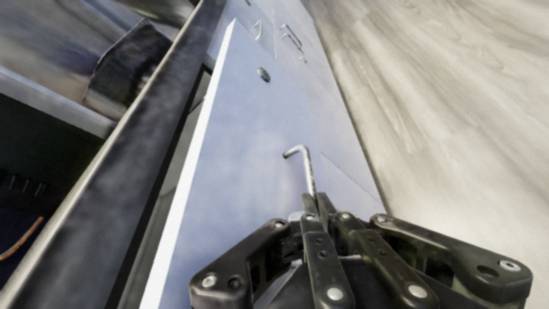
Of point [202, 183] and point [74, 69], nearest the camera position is point [202, 183].
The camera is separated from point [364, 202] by 60.3 cm.
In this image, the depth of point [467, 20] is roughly 97.7 cm.
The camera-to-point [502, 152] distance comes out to 67.6 cm.
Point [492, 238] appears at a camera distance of 60.3 cm.
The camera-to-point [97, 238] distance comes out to 12.5 cm.
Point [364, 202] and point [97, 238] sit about 60.6 cm from each other.
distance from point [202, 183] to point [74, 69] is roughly 28.6 cm
